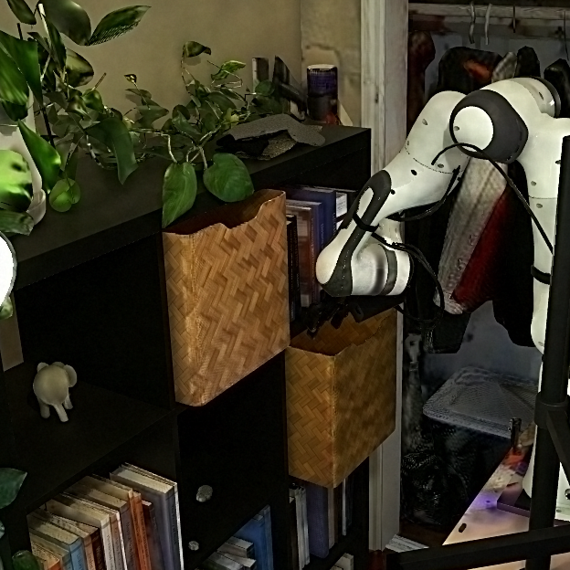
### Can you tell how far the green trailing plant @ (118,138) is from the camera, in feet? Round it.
5 feet.

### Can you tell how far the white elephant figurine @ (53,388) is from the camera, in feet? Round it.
5 feet.

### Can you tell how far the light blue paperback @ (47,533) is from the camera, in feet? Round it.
5 feet.

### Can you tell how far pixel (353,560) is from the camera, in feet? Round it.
8 feet.

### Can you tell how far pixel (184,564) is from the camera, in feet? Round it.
6 feet.

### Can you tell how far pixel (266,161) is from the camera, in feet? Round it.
6 feet.

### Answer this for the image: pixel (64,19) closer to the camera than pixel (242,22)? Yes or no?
Yes.

